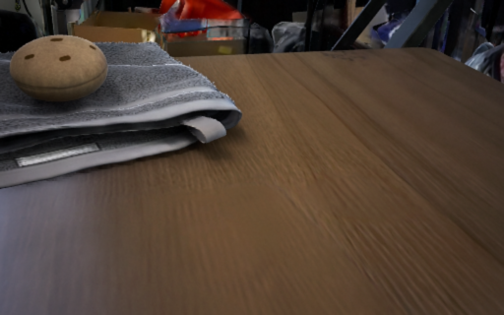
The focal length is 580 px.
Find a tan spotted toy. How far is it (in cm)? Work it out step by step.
Location: (54, 57)
Opposite edges: (9, 68), (108, 68)
Apparent size = 108 − 9 = 99 px
True size ≈ 5.5 cm
Depth = focal length × true size ÷ apparent size = 580 × 5.5 ÷ 99 = 32.2 cm
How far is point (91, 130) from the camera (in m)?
0.330
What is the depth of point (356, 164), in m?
0.328
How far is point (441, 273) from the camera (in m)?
0.237
